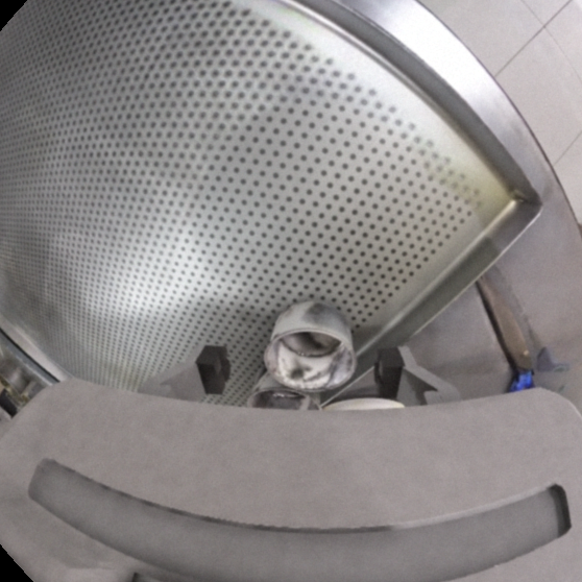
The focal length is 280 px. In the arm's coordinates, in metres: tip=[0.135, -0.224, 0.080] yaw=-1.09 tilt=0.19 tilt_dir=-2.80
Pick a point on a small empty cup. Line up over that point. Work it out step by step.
Small empty cup: pixel (315, 349)
Going straight down, the gripper lands at: (303, 332)
Offset right in the picture ≈ 0.006 m
Offset up in the picture ≈ -0.013 m
Picture right, in the arm's axes = (cos(yaw), sin(yaw)) = (cos(-1.09), sin(-1.09)) = (0.462, -0.887)
Picture up, in the arm's axes = (-sin(yaw), cos(yaw)) = (0.887, 0.462)
Move = offset right × picture right + offset up × picture up = 0.006 × (0.462, -0.887) + (-0.013) × (0.887, 0.462) = (-0.009, -0.011) m
Target = tip + move = (0.135, -0.224) + (-0.009, -0.011) = (0.126, -0.235) m
Length of the move = √((-0.009)² + (-0.011)²) = 0.014 m
Lined up already (within 0.02 m)? 0.014 < 0.02, so yes
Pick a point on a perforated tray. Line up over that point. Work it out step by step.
Perforated tray: pixel (43, 377)
Going straight down, the gripper lands at: (303, 332)
Offset right in the picture ≈ -0.306 m
Offset up in the picture ≈ -0.092 m
Picture right, in the arm's axes = (cos(yaw), sin(yaw)) = (cos(-1.09), sin(-1.09)) = (0.462, -0.887)
Picture up, in the arm's axes = (-sin(yaw), cos(yaw)) = (0.887, 0.462)
Move = offset right × picture right + offset up × picture up = -0.306 × (0.462, -0.887) + (-0.092) × (0.887, 0.462) = (-0.223, 0.229) m
Target = tip + move = (0.135, -0.224) + (-0.223, 0.229) = (-0.088, 0.005) m
Length of the move = √((-0.223)² + 0.229²) = 0.320 m
Lined up already (within 0.02 m)? 0.320 ≥ 0.02, so no
